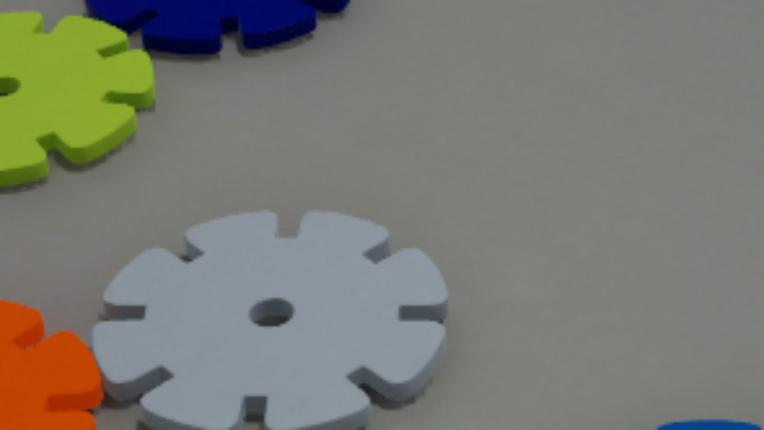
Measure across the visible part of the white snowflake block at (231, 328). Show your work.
Actual size ≈ 3.3 cm
Endpoints: (93, 328), (445, 328)
Size in pixels = 445 - 93 = 352 px
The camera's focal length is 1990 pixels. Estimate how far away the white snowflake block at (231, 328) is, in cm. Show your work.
Depth = focal length · actual size / size in pixels = 1990 · 3.3 / 352 = 18.7 cm
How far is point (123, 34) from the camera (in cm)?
22.8
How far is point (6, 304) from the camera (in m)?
0.188
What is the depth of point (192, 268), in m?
0.192
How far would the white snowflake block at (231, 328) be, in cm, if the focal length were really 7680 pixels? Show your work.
Depth = focal length · actual size / size in pixels = 7680 · 3.3 / 352 = 72.0 cm
